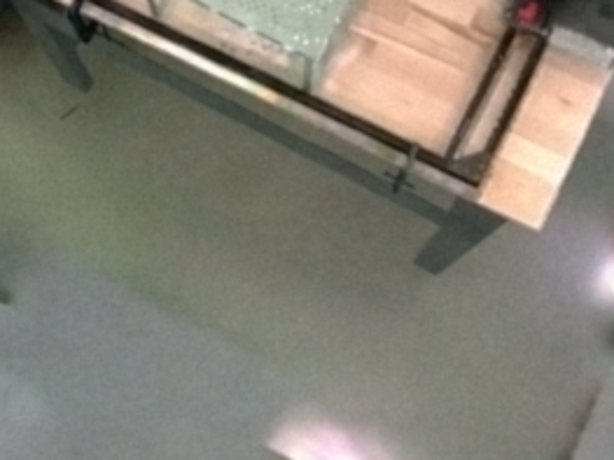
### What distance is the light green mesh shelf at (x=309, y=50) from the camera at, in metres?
~1.24 m

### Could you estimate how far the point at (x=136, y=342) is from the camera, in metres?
~2.10 m

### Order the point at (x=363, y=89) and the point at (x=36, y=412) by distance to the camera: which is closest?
the point at (x=363, y=89)

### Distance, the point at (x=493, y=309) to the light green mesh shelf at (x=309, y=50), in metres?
~1.16 m

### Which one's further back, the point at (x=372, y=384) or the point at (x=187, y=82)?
the point at (x=372, y=384)

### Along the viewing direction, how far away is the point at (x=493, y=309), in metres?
~2.16 m

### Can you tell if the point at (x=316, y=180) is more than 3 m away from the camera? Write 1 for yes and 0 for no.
0

